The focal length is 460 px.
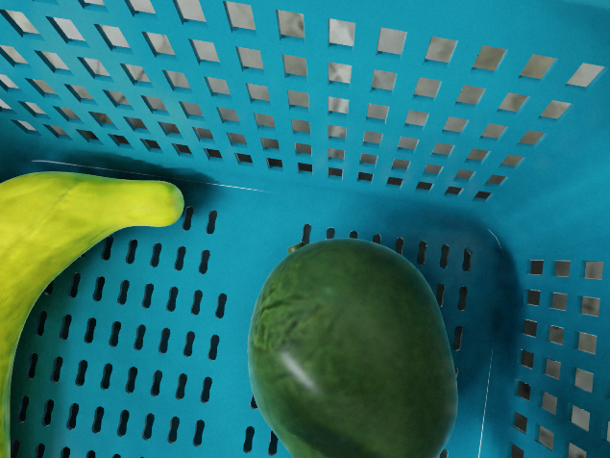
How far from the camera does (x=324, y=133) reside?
0.135 meters

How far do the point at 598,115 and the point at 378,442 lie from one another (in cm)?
9.8

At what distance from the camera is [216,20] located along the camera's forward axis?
0.100 m

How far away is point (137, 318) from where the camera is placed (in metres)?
0.178

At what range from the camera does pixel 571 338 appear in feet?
0.423

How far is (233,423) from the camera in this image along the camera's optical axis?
0.171 m

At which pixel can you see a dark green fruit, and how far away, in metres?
(321, 388), 0.116 metres

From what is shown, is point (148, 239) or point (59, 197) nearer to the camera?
point (59, 197)

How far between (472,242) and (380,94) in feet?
0.280

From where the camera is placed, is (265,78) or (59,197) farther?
(59,197)

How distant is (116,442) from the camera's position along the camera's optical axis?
17.4 centimetres

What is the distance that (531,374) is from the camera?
5.69 inches

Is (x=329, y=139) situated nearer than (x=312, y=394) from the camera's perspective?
No

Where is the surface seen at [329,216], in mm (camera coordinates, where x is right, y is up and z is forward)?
(10, 5, 177)

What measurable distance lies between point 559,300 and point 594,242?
0.055 meters

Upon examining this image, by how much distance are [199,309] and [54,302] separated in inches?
2.02

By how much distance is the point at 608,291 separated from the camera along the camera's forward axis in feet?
0.385

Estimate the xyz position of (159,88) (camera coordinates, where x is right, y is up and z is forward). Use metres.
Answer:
(-0.038, 0.038, 0.130)
